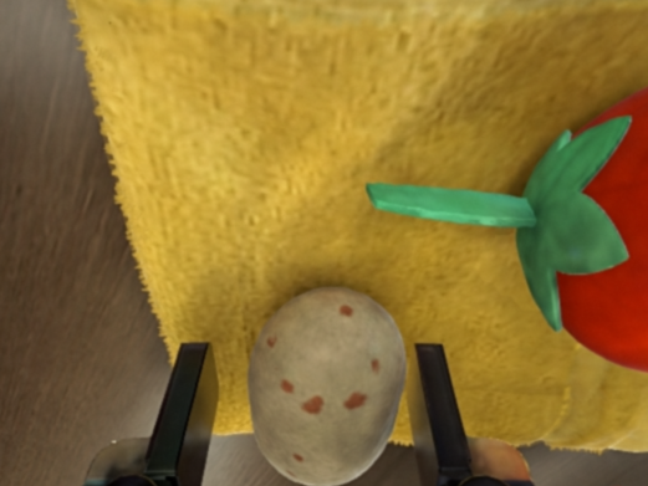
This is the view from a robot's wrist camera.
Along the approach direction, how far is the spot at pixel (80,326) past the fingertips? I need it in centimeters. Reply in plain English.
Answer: Something like 3.2 centimeters.
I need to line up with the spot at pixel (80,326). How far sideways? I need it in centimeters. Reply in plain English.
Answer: That's 8.1 centimeters to the left.
